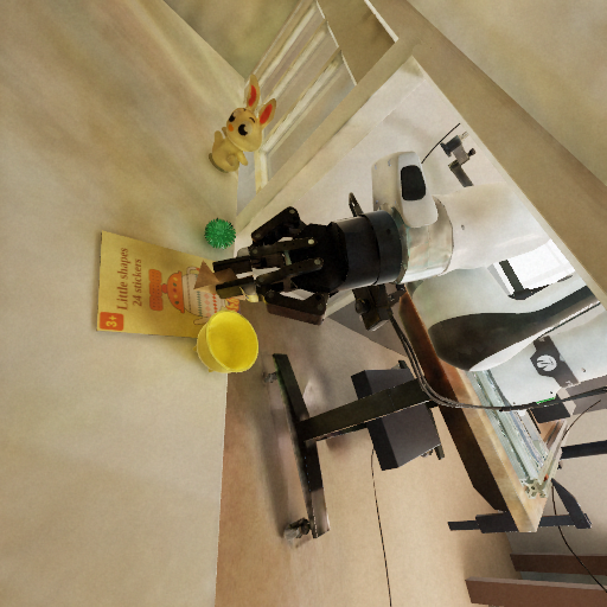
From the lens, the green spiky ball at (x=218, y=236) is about 36.3 centimeters away.
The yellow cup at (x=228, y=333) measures 6.0 centimeters across.
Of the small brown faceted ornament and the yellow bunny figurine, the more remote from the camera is the yellow bunny figurine.
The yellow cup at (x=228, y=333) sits 32.0 centimeters from the camera.
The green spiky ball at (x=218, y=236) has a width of 3.9 centimeters.
